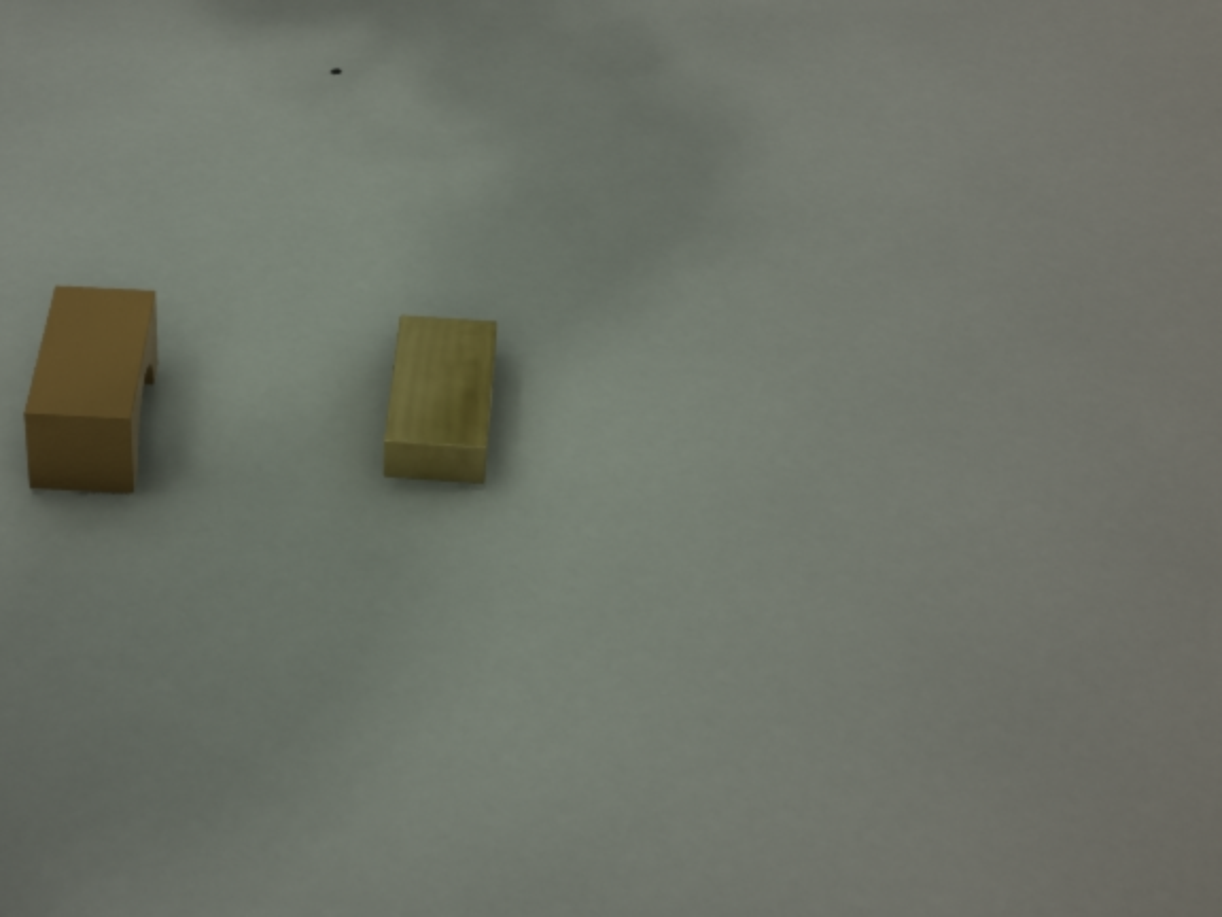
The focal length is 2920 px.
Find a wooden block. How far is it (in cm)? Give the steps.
Pixel: (423, 389)
Opposite edges: (390, 395), (491, 403)
Size in pixels = √((491 − 390)² + (403 − 395)²) = 101 px
Real size ≈ 2.8 cm
Distance = focal length × real size ÷ size in pixels = 2920 × 2.8 ÷ 101 = 81.0 cm
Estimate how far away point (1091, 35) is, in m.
1.000
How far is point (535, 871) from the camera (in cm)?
69.4
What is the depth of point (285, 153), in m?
0.930
